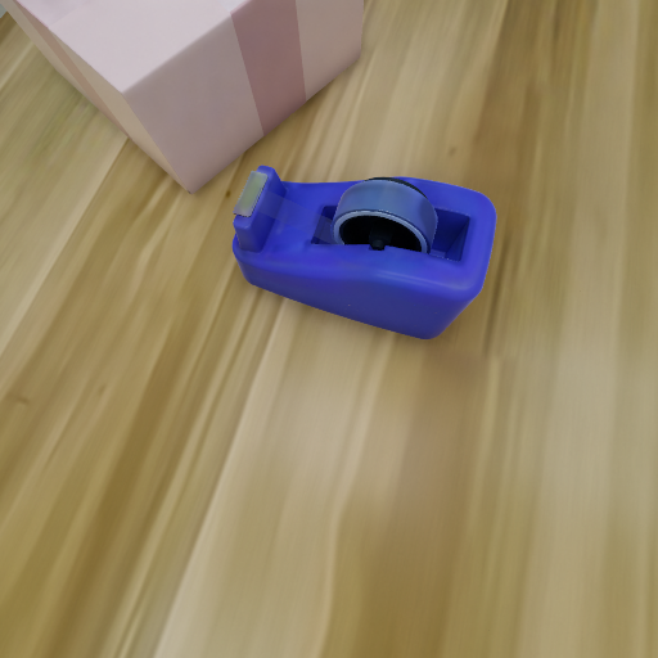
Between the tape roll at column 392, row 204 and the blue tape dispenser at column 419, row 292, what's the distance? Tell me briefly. Best guess: 3.4 centimeters.
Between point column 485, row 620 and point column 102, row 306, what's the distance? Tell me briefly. Best guess: 24.1 centimeters.
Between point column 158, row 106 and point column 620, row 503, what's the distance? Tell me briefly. Best guess: 27.9 centimeters.
